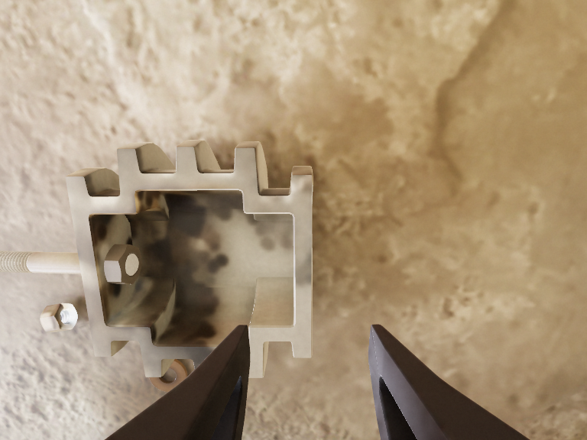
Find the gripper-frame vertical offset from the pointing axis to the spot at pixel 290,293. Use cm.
Down: 2.5cm.
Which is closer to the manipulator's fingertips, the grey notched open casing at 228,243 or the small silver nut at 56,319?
The grey notched open casing.
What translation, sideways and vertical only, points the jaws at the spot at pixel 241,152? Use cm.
Left: 2.6cm, up: 4.9cm.
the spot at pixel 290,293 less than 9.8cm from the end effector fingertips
Yes.
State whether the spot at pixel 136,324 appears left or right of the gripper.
Left.
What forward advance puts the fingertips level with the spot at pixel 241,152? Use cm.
4.7cm.
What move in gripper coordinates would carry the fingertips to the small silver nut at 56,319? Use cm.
Left: 13.6cm, down: 4.8cm, forward: 6.3cm.
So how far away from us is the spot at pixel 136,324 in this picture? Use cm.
15.0cm.
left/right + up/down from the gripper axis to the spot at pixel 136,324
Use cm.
Left: 7.5cm, down: 2.5cm.
